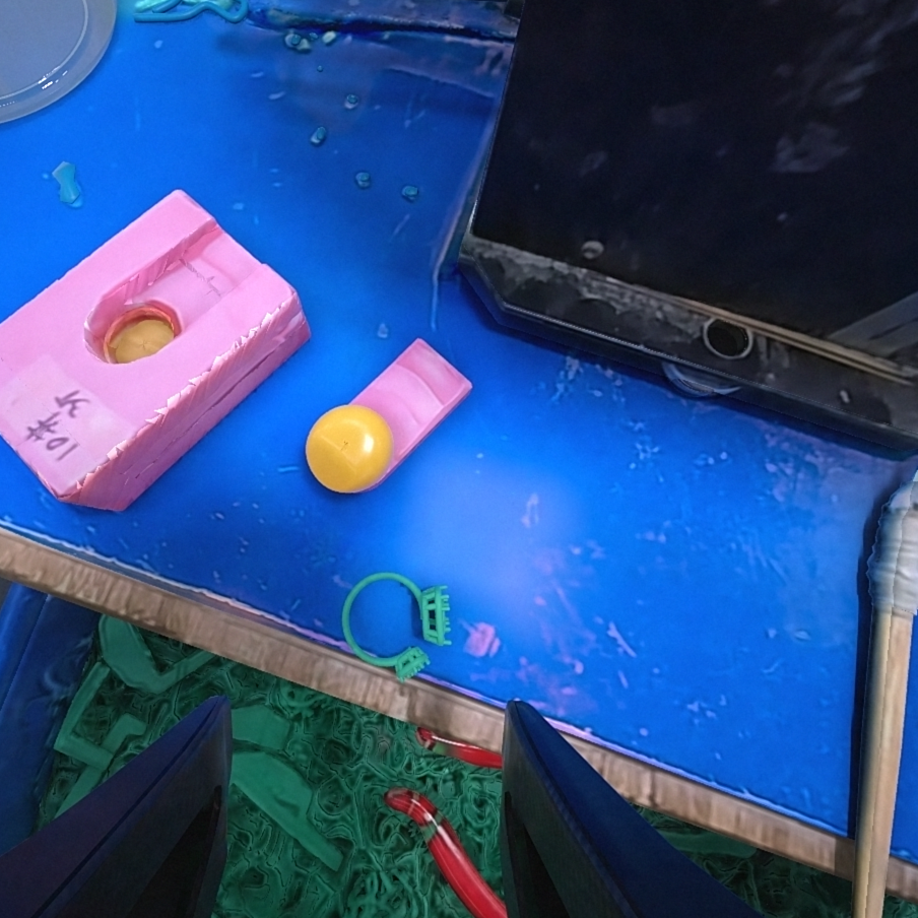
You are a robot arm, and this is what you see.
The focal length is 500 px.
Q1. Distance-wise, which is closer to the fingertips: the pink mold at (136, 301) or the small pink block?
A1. the small pink block

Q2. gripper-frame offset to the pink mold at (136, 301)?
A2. 5.9 centimetres to the left; 7.1 centimetres up; 5.9 centimetres forward

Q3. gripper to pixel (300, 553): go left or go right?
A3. left

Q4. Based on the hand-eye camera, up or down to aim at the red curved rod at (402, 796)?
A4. down

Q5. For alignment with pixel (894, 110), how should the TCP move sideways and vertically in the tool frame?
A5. 8.4 centimetres to the right; 10.0 centimetres up

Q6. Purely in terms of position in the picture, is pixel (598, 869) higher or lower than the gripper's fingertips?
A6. lower

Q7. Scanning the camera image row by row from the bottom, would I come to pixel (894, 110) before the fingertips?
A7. no

